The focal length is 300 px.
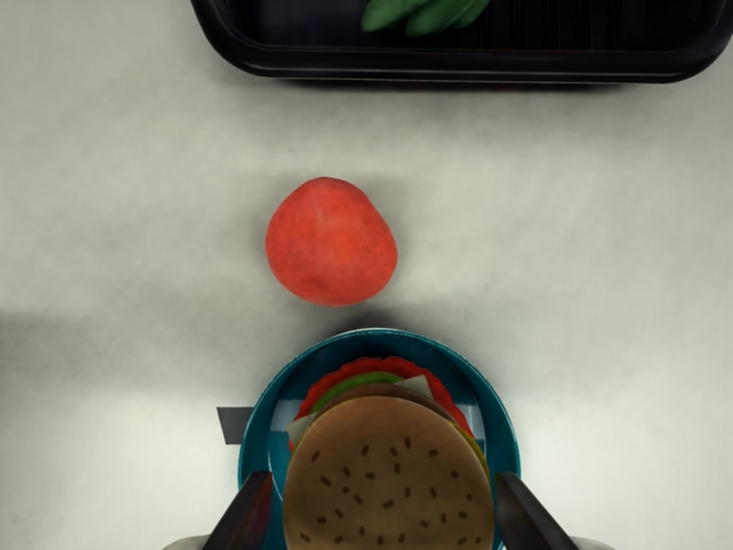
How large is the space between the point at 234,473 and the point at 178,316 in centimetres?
8.2

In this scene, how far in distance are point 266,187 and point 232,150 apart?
27 mm

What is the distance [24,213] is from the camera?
153 millimetres

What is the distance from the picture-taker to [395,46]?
157mm

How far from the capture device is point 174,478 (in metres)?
0.14

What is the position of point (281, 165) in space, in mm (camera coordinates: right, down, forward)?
(-44, -57, 155)

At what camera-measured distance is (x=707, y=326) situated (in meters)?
0.15

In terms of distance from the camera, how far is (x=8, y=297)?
0.493ft

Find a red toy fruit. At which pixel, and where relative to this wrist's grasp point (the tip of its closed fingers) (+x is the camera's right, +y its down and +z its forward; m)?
[323, 243], offset (-0.020, -0.091, -0.018)

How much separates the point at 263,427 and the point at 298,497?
60 millimetres

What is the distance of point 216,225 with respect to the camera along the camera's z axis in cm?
15.3

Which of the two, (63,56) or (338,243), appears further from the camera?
(63,56)

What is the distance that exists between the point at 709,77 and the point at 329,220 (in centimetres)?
22.2

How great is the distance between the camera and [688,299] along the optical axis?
152mm

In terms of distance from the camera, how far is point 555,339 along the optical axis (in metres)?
0.15

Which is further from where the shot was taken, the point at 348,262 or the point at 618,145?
the point at 618,145

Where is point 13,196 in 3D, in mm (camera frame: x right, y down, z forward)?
(-181, -40, 154)
